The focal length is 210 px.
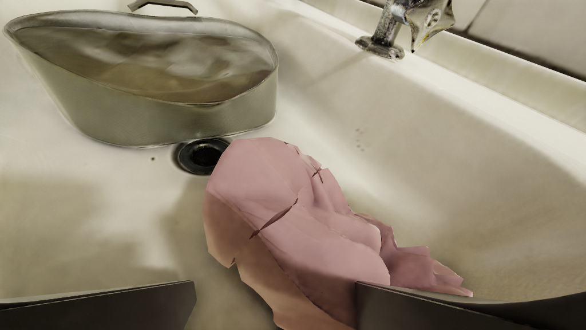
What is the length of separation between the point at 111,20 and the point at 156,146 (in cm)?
15.9

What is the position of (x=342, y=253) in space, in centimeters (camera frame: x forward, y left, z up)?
(8.6, -2.0, -3.6)

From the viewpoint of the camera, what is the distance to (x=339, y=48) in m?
0.23

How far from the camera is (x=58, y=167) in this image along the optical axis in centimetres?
14.9

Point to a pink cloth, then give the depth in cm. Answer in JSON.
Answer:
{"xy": [283, 241], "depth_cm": 8.5}

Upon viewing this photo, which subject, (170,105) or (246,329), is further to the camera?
(170,105)

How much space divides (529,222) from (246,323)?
0.577ft

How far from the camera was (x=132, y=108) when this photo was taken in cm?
15.4

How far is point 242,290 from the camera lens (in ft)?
0.40

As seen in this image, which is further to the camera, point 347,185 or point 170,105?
point 347,185

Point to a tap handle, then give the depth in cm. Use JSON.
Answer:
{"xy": [432, 14], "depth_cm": 16.5}

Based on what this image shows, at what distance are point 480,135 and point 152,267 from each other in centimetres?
22.8

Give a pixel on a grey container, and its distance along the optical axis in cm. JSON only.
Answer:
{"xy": [103, 93], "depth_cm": 14.9}

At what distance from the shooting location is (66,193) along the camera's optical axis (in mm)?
138

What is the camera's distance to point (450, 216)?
159 millimetres

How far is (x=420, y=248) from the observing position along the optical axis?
4.88 inches

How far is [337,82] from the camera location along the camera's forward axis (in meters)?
0.23

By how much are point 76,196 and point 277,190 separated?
0.460 feet

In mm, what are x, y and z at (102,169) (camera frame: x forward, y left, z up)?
(157, 144, -3)

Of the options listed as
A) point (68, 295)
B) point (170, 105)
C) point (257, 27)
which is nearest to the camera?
point (68, 295)
